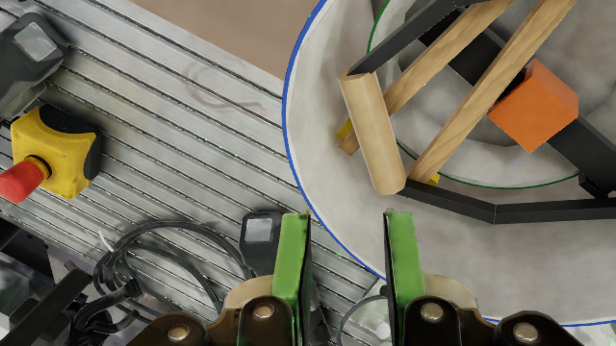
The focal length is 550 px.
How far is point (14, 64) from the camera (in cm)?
51.8
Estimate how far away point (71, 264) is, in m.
0.743
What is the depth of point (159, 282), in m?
0.739
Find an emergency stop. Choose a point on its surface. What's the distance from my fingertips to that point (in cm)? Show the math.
Where the fingertips would meet: at (349, 243), depth ≈ 16.7 cm
Emergency stop: at (50, 146), depth ≈ 55.7 cm
Forward = object depth - fingertip depth = 55.7 - 16.7 = 39.0 cm
Right of the fingertips ≈ -27.2 cm
Down from the fingertips ≈ -4.8 cm
Distance = √(forward² + right² + down²) = √(39.0² + (-27.2)² + (-4.8)²) = 47.8 cm
